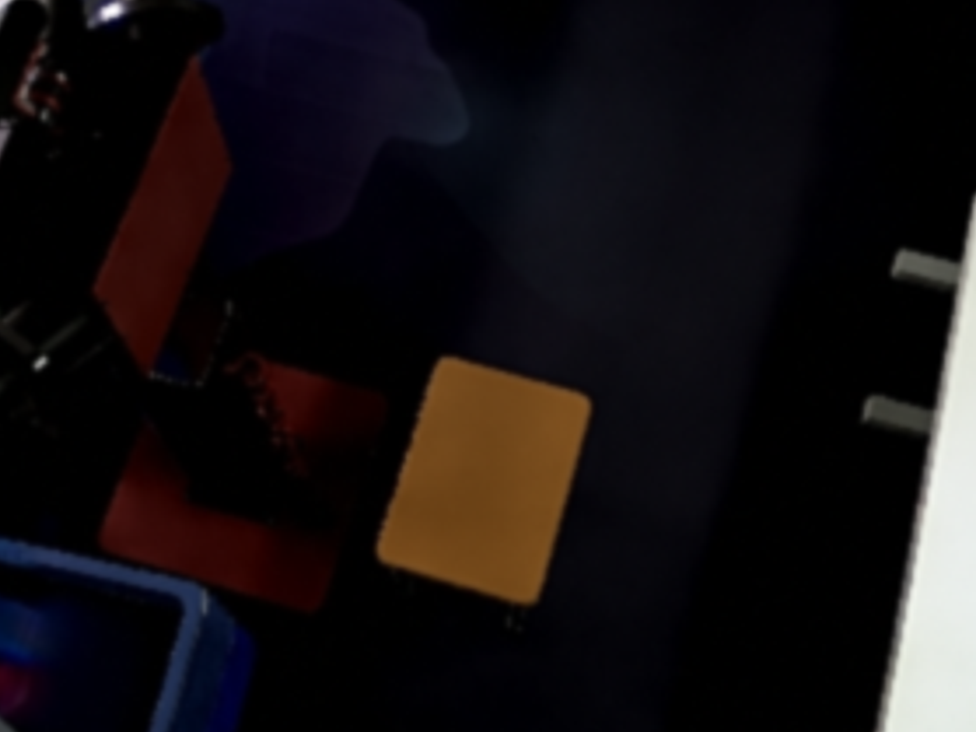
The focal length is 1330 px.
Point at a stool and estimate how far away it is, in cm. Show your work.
Position in the image: (488, 464)
Opposite edges: (454, 584), (517, 374)
Size in pixels = √((517 − 454)² + (584 − 374)²) = 219 px
True size ≈ 37.9 cm
Distance = focal length × true size ÷ size in pixels = 1330 × 37.9 ÷ 219 = 230.2 cm
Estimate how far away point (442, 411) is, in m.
2.287
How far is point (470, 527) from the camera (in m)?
2.216
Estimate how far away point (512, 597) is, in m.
2.174
